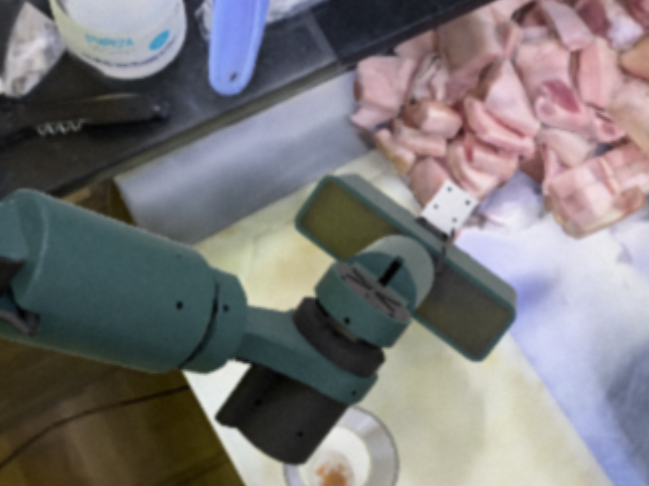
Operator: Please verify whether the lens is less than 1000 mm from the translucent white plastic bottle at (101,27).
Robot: yes
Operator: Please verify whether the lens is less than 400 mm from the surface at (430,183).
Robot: no
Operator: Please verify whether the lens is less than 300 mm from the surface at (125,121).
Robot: no
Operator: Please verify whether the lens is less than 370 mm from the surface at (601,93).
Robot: no
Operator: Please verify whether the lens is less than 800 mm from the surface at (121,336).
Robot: yes
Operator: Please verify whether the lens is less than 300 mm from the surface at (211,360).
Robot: no
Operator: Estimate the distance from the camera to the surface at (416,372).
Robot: It's 842 mm away.
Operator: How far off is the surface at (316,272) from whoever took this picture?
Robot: Estimated at 862 mm.
